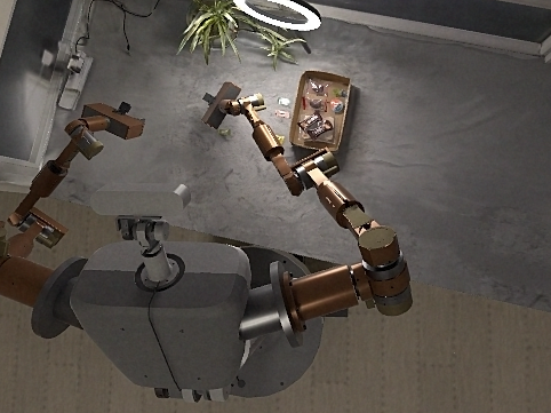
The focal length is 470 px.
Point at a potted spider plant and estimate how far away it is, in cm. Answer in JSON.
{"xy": [205, 15], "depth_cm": 151.6}
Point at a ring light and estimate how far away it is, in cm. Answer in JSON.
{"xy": [306, 8], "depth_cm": 126.4}
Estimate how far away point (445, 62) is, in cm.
166.3
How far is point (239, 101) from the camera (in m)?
1.41
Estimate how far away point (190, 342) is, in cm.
85.4
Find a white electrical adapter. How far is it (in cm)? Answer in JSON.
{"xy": [77, 64], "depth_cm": 169.8}
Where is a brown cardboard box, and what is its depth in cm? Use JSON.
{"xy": [338, 80], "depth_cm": 166.7}
